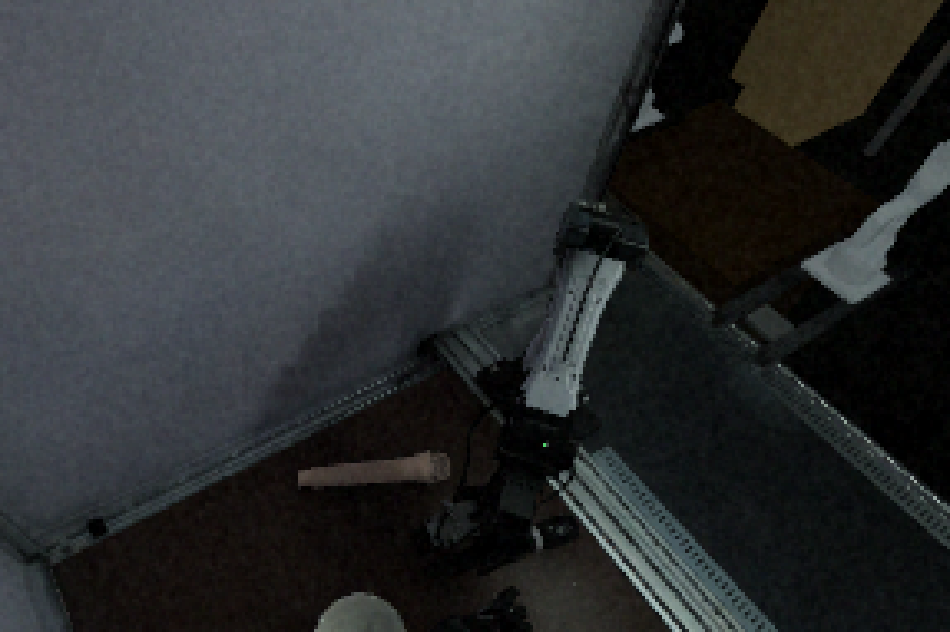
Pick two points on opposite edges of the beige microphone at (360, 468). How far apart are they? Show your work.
Actual span ≈ 23.3 cm
Opposite edges: (298, 471), (449, 465)
Span in the image = √((449 - 298)² + (471 - 465)²) = 151 px
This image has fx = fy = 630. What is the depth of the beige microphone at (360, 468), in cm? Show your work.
Distance = focal length × actual span / span in the image = 630 × 23.3 / 151 = 97.2 cm
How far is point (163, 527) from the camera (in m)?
0.938
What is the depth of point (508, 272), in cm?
114.4
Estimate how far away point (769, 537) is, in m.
0.972
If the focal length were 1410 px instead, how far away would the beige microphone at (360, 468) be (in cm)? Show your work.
Distance = focal length × actual span / span in the image = 1410 × 23.3 / 151 = 217.6 cm
